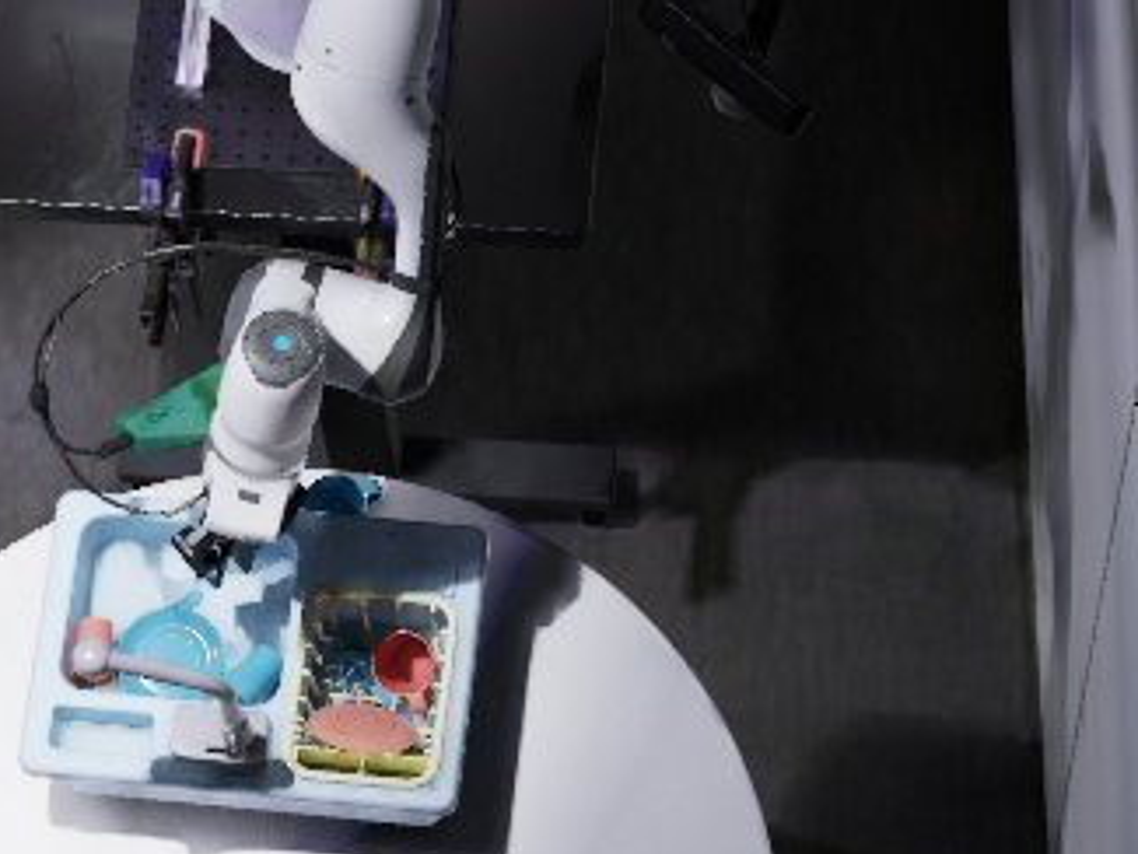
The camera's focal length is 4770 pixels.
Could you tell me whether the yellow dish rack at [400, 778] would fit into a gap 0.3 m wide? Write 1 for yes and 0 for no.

1

